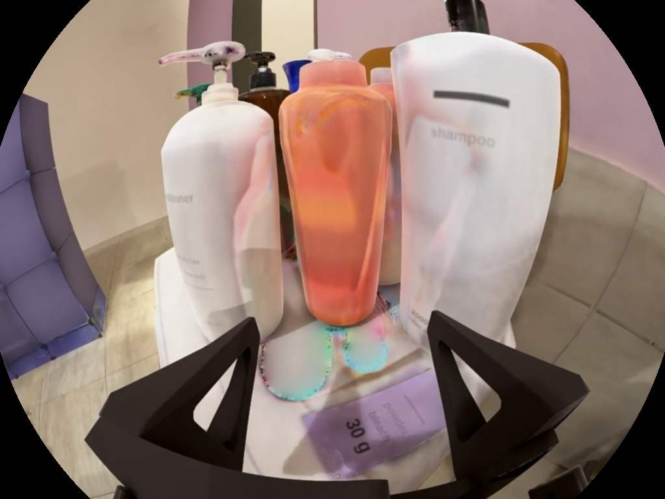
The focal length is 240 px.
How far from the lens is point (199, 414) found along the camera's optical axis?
13.0cm

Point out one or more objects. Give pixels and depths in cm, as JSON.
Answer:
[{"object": "large white pump bottle", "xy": [462, 242], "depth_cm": 12.0}, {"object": "purple sachet", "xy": [417, 421], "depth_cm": 12.6}, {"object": "orange bottle", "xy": [344, 193], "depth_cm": 14.6}]

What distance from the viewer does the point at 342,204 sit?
0.150 m

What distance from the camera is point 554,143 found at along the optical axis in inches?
3.15

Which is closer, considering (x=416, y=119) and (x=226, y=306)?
(x=416, y=119)

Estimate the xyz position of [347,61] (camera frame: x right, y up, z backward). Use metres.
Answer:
(0.010, 0.118, -0.118)

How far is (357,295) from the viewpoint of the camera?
0.635 ft

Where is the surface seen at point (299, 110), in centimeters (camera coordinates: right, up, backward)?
(-2.0, 8.4, -12.7)

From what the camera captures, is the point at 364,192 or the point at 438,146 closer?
the point at 438,146

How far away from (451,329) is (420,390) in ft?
0.323

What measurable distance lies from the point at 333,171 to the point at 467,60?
9.9 cm

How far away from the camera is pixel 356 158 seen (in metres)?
0.134

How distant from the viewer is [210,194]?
12.5 centimetres

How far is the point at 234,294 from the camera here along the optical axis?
0.525 ft

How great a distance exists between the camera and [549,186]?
0.305 ft

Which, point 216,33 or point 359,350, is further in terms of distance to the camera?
point 216,33

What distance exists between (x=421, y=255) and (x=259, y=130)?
0.129m

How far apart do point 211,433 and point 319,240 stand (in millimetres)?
135
